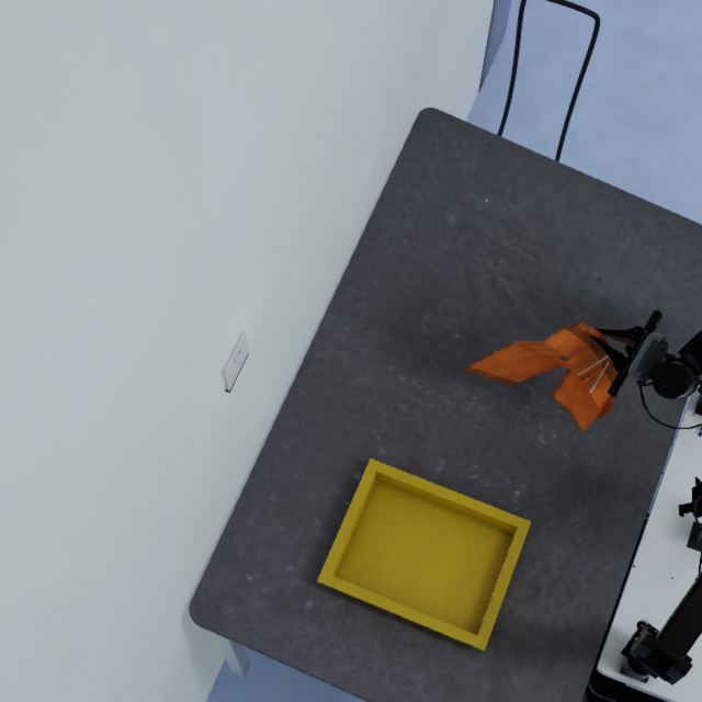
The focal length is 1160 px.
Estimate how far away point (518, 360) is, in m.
2.291
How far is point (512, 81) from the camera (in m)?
3.428
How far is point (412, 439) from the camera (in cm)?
251.8
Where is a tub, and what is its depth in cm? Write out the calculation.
Location: (443, 566)
Opposite edges: (343, 520), (507, 586)
Size in the image = √((507 − 343)² + (586 − 520)²) = 177 px
Physical size ≈ 35.6 cm
Depth = focal length × physical size ÷ size in the image = 1160 × 35.6 ÷ 177 = 233.3 cm
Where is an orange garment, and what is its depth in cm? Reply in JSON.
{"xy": [590, 406], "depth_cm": 230.9}
